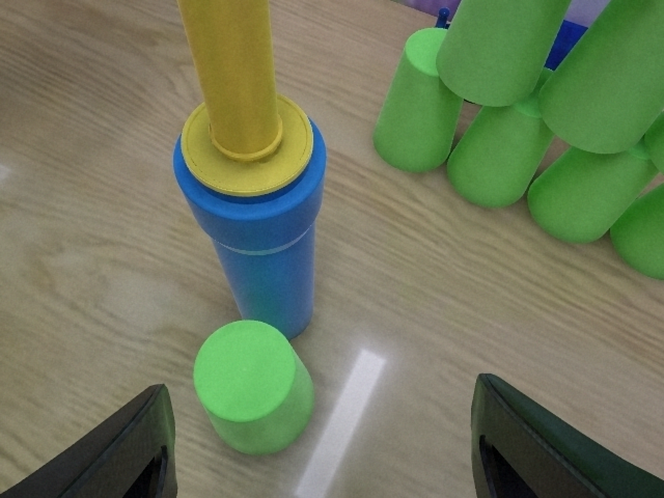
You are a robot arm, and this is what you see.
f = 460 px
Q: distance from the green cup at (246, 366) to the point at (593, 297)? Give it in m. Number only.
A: 0.241
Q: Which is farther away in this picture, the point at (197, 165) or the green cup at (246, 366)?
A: green cup at (246, 366)
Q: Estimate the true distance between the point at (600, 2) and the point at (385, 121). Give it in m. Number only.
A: 0.210
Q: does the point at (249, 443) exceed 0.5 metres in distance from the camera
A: No
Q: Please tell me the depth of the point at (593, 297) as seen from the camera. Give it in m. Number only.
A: 0.310
